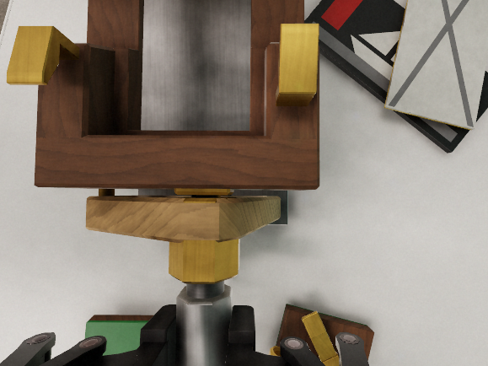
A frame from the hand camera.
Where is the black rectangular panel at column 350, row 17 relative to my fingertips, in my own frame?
8.1 cm to the right / 16.7 cm up / 4.4 cm forward
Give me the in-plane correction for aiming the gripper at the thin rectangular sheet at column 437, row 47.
13.3 cm to the right / 14.5 cm up
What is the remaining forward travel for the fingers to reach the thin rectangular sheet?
4.2 cm
